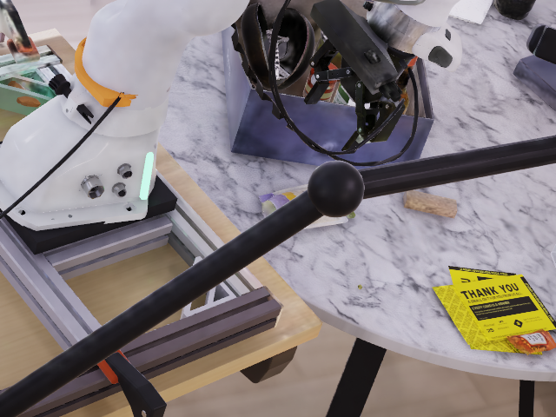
Looking at this photo, what's the depth of the yellow packet at [482, 306] (feet)? Round it. Number only. 7
Of the wooden block at [426, 201] and the spot at pixel [45, 294], which one is farther from the camera? wooden block at [426, 201]
depth of the spot at pixel [350, 1]
Use feet. Round it. Number only. 8
